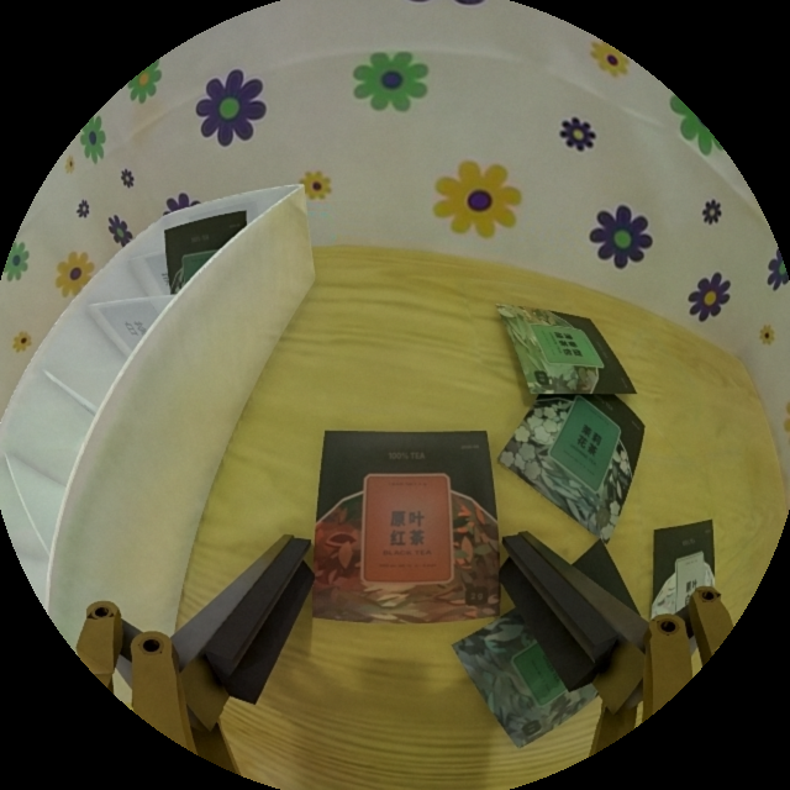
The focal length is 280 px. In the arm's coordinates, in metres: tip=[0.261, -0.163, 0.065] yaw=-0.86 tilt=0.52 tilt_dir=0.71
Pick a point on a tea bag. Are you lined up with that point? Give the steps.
Tea bag: at (554, 449)
Where the gripper would land: (405, 551)
Gap right in the picture: about 0.076 m
Gap up in the picture: about 0.043 m
Picture right, in the arm's axes = (cos(yaw), sin(yaw)) = (cos(-0.86), sin(-0.86)) = (0.652, -0.758)
Picture up, in the arm's axes = (-sin(yaw), cos(yaw)) = (0.758, 0.652)
Move = gap right * picture right + gap up * picture up = 0.076 * (0.652, -0.758) + 0.043 * (0.758, 0.652) = (0.082, -0.030) m
Target = tip + move = (0.261, -0.163) + (0.082, -0.030) = (0.343, -0.193) m
Distance to move = sqrt(0.082^2 + (-0.030)^2) = 0.087 m
Lined up (within 0.02 m)? 0.087 >= 0.02, so no
